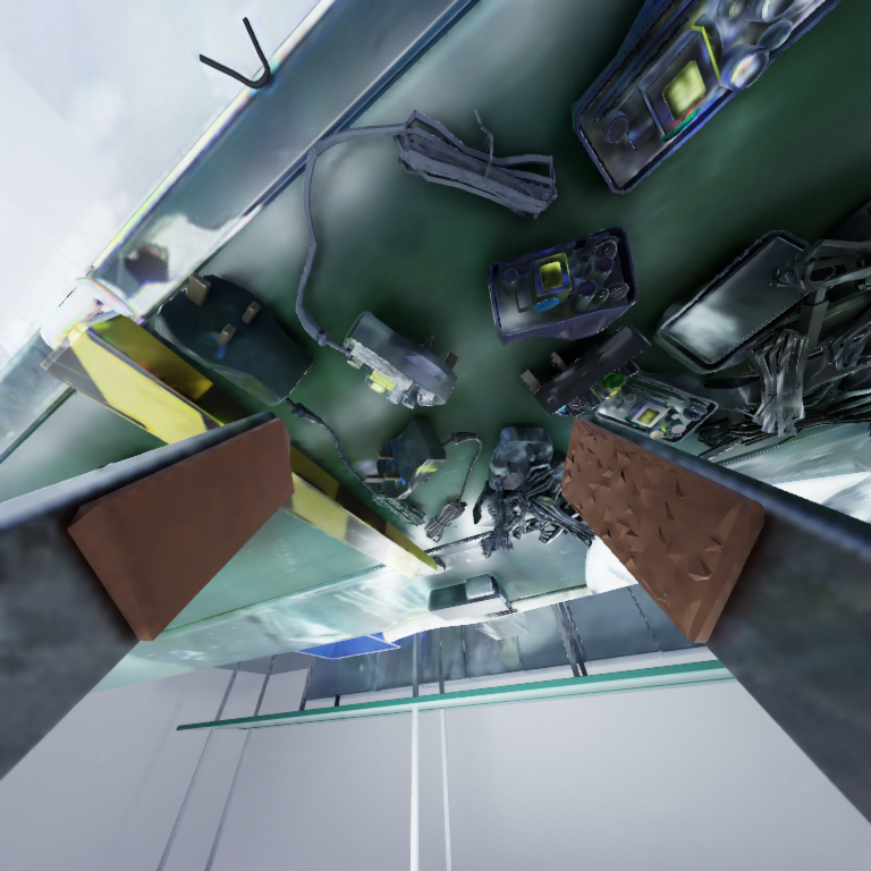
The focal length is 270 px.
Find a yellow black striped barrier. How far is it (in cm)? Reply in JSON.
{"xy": [112, 341], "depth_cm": 16.5}
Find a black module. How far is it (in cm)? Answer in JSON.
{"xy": [584, 290], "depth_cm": 13.7}
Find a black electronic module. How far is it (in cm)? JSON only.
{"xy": [248, 361], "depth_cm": 16.6}
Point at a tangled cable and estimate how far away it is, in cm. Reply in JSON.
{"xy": [789, 383], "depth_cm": 17.8}
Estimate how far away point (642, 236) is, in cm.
16.8
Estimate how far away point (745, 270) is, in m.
0.159
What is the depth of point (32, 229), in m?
0.147
